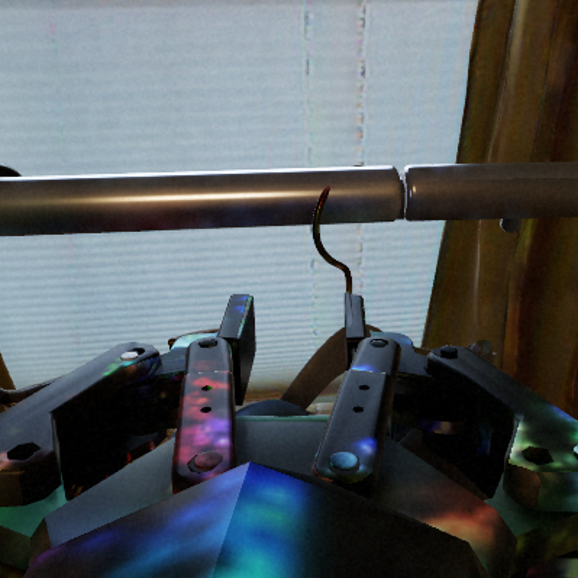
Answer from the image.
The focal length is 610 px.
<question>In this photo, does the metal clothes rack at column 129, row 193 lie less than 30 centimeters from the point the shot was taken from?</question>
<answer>Yes.</answer>
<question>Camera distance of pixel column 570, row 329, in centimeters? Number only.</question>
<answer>106.9</answer>
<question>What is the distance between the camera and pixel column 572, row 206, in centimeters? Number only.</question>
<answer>23.2</answer>
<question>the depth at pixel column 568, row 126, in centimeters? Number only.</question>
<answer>97.6</answer>
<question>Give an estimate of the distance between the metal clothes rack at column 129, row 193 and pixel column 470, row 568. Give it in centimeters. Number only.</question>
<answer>18.3</answer>
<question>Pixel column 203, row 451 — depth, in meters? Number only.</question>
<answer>0.115</answer>
